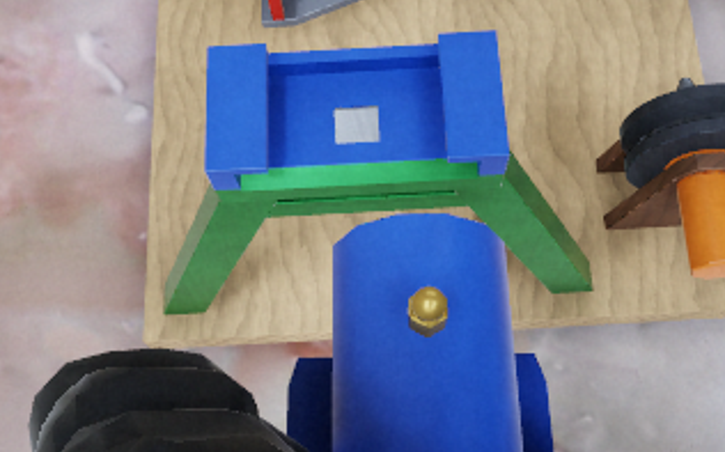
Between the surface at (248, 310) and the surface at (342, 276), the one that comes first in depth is the surface at (342, 276).
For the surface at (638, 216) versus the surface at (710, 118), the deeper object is the surface at (638, 216).
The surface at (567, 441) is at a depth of 25.6 cm.
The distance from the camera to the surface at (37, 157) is 30.1 cm.
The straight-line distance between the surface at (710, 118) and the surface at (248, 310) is 14.2 cm.
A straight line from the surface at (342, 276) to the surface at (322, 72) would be 5.2 cm long.
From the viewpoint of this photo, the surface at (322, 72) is 16.2 cm away.
